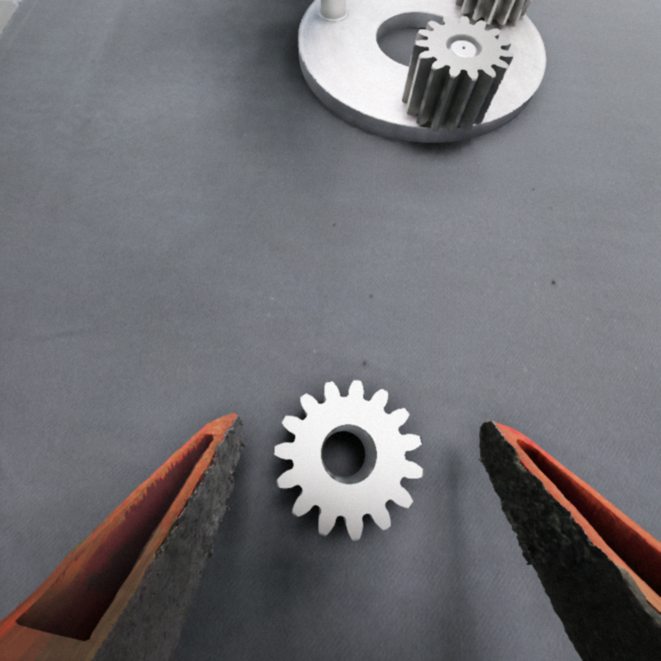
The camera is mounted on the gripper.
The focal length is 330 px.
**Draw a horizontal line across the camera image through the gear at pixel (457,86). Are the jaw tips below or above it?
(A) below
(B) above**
(A) below

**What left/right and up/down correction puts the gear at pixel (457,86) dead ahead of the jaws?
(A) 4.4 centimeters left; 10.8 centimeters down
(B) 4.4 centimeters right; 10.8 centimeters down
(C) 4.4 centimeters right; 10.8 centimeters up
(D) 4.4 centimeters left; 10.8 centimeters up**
(C) 4.4 centimeters right; 10.8 centimeters up

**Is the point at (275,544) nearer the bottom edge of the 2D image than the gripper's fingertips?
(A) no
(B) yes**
(B) yes

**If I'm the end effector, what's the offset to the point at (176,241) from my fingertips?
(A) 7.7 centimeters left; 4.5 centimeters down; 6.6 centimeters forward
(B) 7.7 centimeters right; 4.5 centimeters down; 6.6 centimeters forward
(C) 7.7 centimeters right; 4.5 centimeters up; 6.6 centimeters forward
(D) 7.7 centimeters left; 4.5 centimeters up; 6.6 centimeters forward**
(D) 7.7 centimeters left; 4.5 centimeters up; 6.6 centimeters forward

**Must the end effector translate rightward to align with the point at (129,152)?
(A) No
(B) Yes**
(A) No

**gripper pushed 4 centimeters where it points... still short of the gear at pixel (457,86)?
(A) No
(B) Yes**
(B) Yes

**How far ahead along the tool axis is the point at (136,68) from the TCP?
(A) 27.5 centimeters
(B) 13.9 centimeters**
(B) 13.9 centimeters

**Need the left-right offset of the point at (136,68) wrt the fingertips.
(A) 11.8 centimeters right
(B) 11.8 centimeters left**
(B) 11.8 centimeters left

